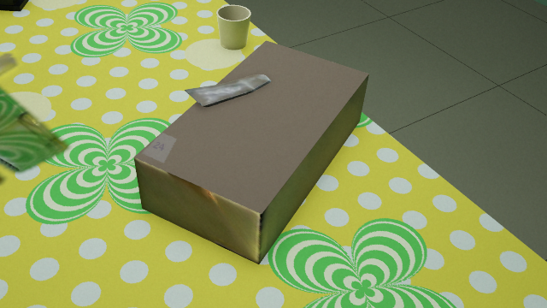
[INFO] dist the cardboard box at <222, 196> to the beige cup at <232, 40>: 37.3 cm
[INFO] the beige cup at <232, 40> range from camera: 80.2 cm
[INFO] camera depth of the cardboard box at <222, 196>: 49.1 cm
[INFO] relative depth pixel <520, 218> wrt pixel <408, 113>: -33.6 cm
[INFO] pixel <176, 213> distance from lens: 54.4 cm
